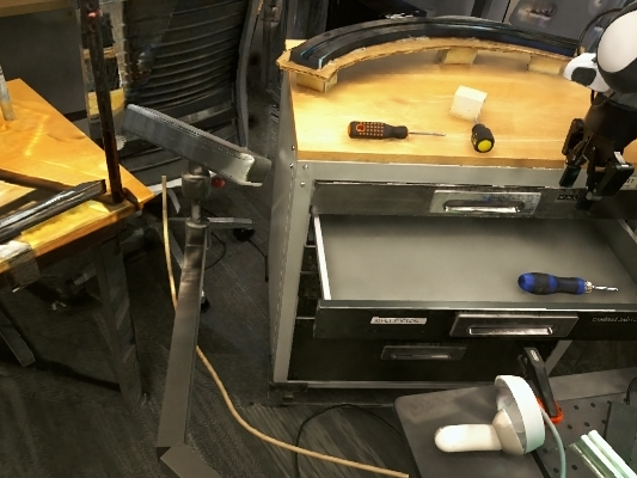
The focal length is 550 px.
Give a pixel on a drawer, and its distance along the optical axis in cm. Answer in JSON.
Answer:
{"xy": [342, 196], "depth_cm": 100.5}

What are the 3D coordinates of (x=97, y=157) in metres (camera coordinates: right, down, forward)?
(-0.460, -0.170, 1.117)

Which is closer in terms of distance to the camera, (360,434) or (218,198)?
(360,434)

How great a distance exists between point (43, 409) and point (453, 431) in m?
1.207

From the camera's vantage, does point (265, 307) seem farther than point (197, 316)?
Yes

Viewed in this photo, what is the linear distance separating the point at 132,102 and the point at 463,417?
0.951 meters

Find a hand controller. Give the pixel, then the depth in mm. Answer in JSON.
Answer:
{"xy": [514, 410], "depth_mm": 748}

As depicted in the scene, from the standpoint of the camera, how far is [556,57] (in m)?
1.205

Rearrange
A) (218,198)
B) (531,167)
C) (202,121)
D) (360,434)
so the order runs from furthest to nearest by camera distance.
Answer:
(218,198) > (360,434) > (202,121) > (531,167)

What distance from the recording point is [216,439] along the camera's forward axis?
1.454 metres

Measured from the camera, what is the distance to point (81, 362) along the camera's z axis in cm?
157.1

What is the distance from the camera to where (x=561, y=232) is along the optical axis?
1187 mm

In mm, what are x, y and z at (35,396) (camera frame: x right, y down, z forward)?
(-788, 437, 1473)

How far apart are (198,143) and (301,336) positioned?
2.674 feet

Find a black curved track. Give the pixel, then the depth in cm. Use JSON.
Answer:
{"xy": [311, 67], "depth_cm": 104.0}

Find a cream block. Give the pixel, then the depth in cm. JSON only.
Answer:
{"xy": [469, 103], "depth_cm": 104.8}

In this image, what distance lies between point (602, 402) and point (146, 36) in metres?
1.052

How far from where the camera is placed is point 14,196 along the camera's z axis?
997 mm

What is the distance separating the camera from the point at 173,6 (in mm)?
1136

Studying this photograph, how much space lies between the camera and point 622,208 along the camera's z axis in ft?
3.580

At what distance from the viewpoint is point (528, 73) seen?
125.7 cm
